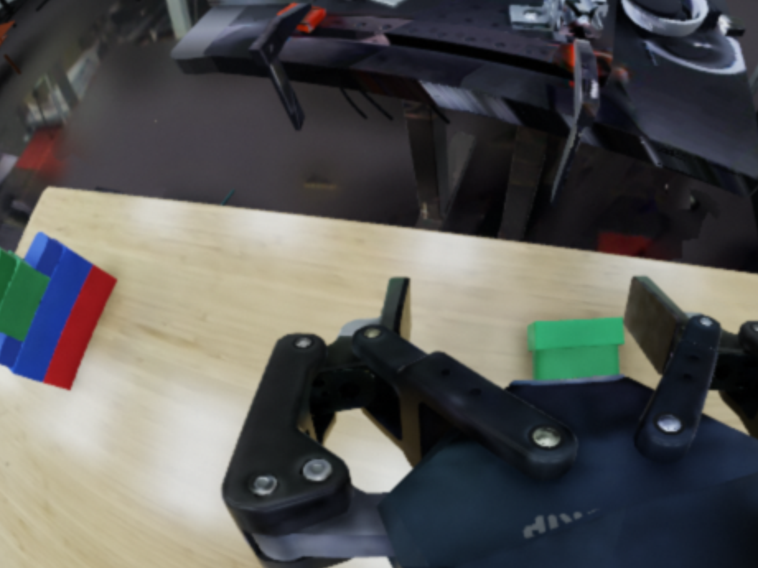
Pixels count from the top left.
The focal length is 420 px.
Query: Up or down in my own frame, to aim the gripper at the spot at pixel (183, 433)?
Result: In the tool frame, pointing straight at the spot at pixel (183, 433) requires the gripper to move down.
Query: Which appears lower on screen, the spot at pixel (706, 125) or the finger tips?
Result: In the picture, the finger tips appear lower than the spot at pixel (706, 125).
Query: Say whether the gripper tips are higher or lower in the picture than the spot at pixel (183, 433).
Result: In the picture, the gripper tips appear higher than the spot at pixel (183, 433).
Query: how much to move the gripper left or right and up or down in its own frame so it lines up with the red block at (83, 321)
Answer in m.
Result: You'd move 0.369 meters to the left and 0.097 meters down.
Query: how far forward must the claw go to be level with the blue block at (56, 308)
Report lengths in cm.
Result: Around 7.0 centimeters forward.
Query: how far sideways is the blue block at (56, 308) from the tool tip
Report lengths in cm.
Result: Maybe 37.0 centimeters to the left.
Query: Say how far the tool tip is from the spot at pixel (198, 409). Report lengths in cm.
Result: About 27.5 centimeters from the spot at pixel (198, 409).
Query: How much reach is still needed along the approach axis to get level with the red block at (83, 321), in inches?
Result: Around 3.7 inches to go.
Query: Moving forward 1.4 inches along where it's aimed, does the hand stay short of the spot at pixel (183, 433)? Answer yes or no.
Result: Yes.
